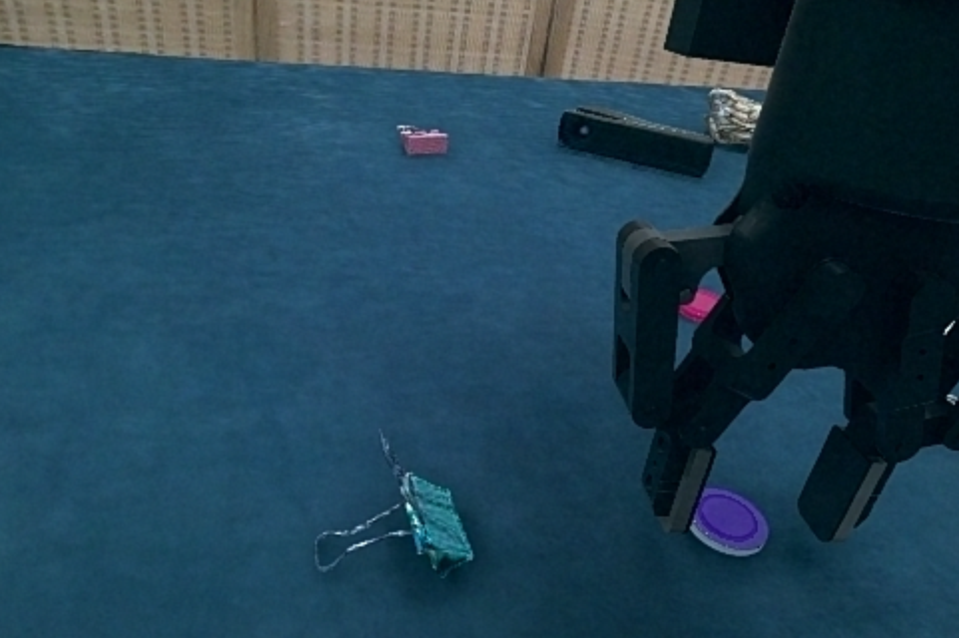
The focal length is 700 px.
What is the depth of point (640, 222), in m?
0.209
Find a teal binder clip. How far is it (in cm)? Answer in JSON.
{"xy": [451, 553], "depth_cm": 23.8}
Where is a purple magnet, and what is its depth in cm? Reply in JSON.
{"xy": [738, 523], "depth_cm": 26.2}
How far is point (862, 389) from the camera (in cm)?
23.9
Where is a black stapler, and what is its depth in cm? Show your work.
Location: (660, 154)
Opposite edges: (560, 122), (711, 156)
Span in the image = √((711 − 560)² + (156 − 122)²) = 155 px
Physical span ≈ 12.3 cm
Distance = focal length × physical span ÷ span in the image = 700 × 12.3 ÷ 155 = 55.5 cm
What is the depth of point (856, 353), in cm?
21.0
